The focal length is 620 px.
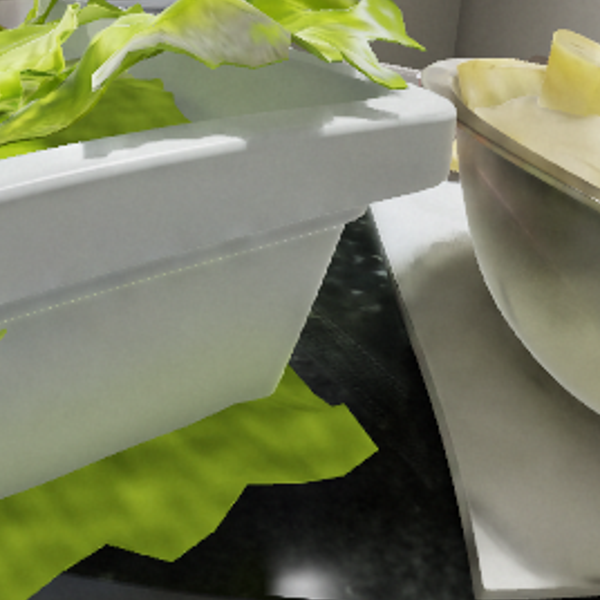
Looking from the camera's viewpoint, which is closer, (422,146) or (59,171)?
(59,171)

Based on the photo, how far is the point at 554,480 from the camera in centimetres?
23.9

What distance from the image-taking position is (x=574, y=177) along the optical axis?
196mm

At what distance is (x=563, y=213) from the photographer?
0.698 ft

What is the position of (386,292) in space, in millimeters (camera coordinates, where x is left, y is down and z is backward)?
(-50, -5, -354)

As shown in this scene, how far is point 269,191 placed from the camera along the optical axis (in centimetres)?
10.5

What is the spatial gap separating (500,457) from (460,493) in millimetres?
26

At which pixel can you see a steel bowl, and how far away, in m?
(563, 260), 0.222 m

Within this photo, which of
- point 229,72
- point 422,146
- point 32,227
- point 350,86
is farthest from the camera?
point 229,72

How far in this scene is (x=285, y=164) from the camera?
104 mm

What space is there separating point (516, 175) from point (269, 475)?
0.151 meters

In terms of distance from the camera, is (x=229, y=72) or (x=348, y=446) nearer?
(x=348, y=446)

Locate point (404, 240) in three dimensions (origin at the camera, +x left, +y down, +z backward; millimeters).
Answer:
(-66, -37, -388)

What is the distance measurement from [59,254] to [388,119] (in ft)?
0.223

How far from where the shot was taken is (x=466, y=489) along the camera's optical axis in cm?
22.9

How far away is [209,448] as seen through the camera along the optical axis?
16.0 centimetres

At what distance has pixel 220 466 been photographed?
15.5 centimetres

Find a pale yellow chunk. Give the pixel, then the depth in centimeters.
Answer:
(594, 77), 24.3 centimeters

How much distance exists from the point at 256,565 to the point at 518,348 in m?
0.182
